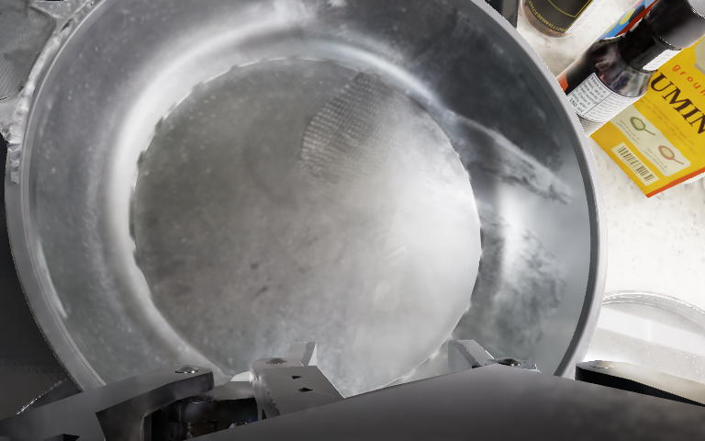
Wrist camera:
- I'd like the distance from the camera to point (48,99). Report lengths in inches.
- I'd say 9.2 inches.
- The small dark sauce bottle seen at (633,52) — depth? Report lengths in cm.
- Depth: 36.0 centimetres.
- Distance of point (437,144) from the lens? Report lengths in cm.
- 34.2 centimetres from the camera.
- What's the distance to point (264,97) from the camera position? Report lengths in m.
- 0.319 metres.
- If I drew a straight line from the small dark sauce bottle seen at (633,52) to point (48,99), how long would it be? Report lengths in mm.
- It's about 330 millimetres.
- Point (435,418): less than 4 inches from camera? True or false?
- True
